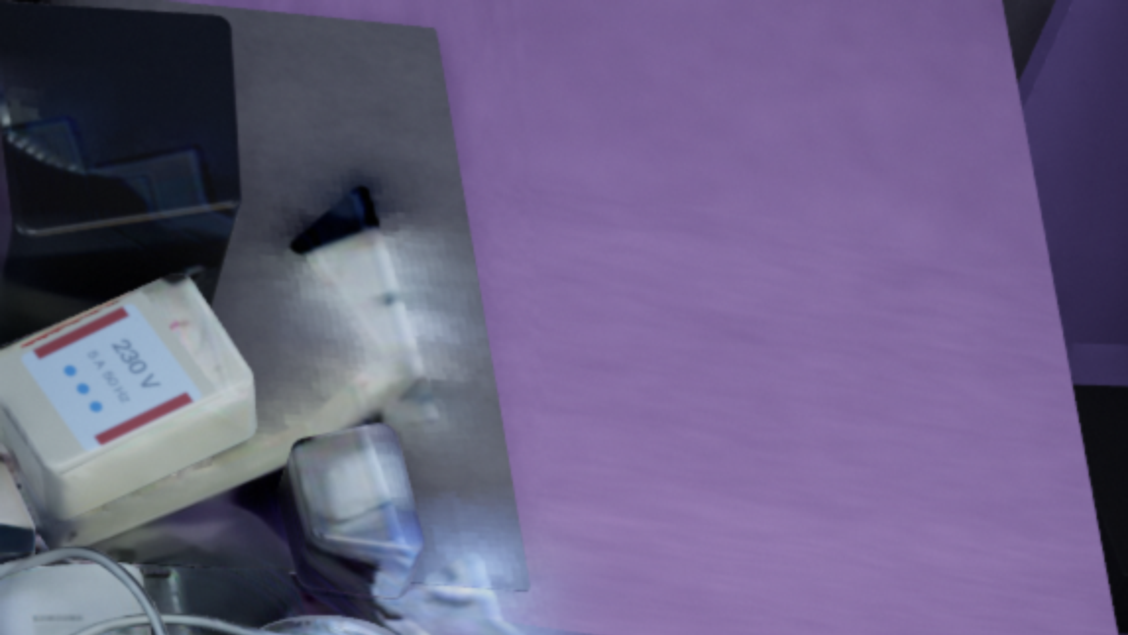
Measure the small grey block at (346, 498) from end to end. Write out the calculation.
True size ~ 5.5 cm
Edge pixels: (331, 432), (368, 595)
Size in the image = sqrt((368 - 331)**2 + (595 - 432)**2) = 167 px
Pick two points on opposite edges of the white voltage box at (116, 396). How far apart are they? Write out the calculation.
True size ~ 7.9 cm
Edge pixels: (5, 446), (233, 344)
Size in the image = sqrt((233 - 5)**2 + (446 - 344)**2) = 250 px
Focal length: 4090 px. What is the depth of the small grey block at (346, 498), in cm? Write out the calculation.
Distance from the camera = focal length * true size / size in the image = 4090 * 5.5 / 167 = 134.7 cm
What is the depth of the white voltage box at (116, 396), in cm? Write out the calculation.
Distance from the camera = focal length * true size / size in the image = 4090 * 7.9 / 250 = 129.2 cm
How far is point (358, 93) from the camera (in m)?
1.485
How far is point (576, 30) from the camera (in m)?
1.547
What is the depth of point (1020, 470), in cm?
144.9
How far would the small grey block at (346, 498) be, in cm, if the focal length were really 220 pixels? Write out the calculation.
Distance from the camera = focal length * true size / size in the image = 220 * 5.5 / 167 = 7.2 cm
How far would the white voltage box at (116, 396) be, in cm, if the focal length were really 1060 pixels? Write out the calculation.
Distance from the camera = focal length * true size / size in the image = 1060 * 7.9 / 250 = 33.5 cm
